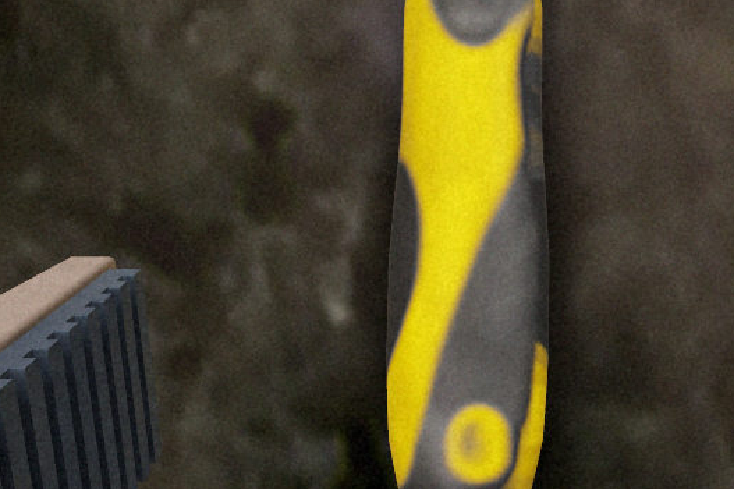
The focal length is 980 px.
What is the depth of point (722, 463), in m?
0.149
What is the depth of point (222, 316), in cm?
14.8
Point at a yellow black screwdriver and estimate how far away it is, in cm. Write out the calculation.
Location: (465, 89)
Edges: (388, 257), (548, 257)
Size in pixels = 548 - 388 = 160 px
Real size ≈ 2.1 cm
Depth = focal length × real size / size in pixels = 980 × 2.1 / 160 = 12.9 cm
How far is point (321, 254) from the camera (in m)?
0.148
